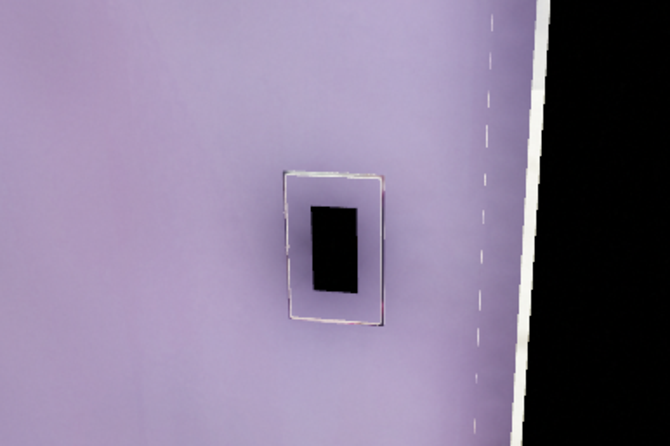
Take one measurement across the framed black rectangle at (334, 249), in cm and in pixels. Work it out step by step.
Physical size: about 7.0 cm
Edge pixels: (334, 206), (334, 291)
Size in the image = 291 - 206 = 85 px
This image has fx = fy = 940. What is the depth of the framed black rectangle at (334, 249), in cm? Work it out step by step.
Depth = focal length * physical size / size in the image = 940 * 7.0 / 85 = 77.4 cm
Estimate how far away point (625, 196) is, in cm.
62.2
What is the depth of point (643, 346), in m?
0.659
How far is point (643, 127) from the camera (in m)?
0.602
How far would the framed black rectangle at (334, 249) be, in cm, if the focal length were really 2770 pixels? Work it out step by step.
Depth = focal length * physical size / size in the image = 2770 * 7.0 / 85 = 228.1 cm
